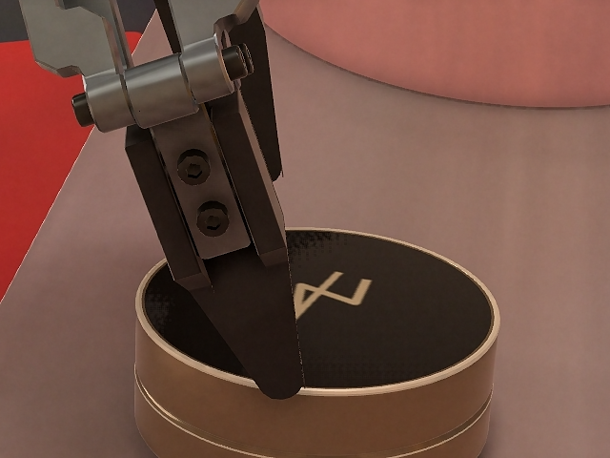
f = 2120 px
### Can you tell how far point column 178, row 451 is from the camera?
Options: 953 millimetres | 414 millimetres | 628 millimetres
414 millimetres

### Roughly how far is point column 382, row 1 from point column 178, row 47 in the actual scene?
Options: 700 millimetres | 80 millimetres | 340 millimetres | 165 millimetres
165 millimetres

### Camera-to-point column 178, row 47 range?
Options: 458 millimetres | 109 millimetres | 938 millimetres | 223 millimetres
458 millimetres

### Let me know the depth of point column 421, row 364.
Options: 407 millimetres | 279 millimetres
407 millimetres

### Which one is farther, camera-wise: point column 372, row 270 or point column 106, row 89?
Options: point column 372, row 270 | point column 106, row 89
point column 372, row 270

